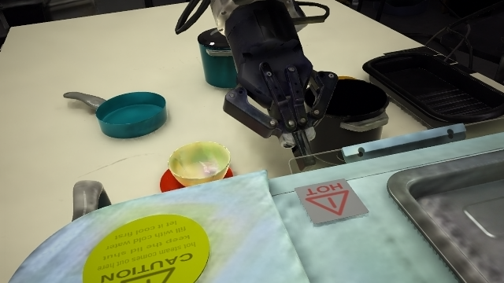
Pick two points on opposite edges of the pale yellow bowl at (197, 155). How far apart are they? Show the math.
Actual span ≈ 8.1 cm
Edges: (169, 169), (230, 155)
Span in pixels = √((230 − 169)² + (169 − 155)²) = 63 px
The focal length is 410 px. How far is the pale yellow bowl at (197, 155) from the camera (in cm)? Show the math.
Distance = focal length × actual span / span in pixels = 410 × 8.1 / 63 = 52.7 cm
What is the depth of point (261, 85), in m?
0.42
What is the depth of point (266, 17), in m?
0.42
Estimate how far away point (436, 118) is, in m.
0.61
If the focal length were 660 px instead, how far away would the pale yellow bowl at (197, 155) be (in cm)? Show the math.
Distance = focal length × actual span / span in pixels = 660 × 8.1 / 63 = 84.9 cm
